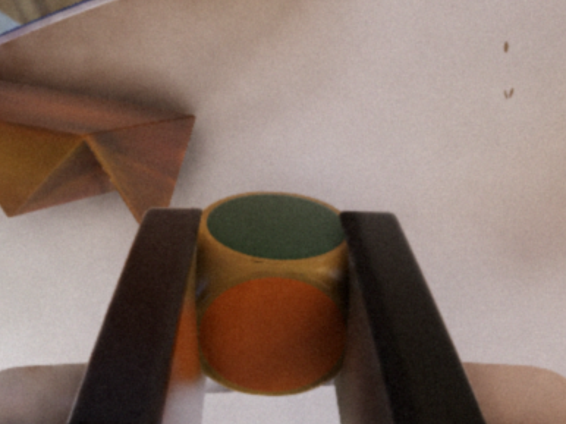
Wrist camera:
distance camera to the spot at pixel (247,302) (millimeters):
61
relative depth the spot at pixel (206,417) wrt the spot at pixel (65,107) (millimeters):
48
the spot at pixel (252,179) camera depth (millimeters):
124
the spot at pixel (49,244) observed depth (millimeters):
134
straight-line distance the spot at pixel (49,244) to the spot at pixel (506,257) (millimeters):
110
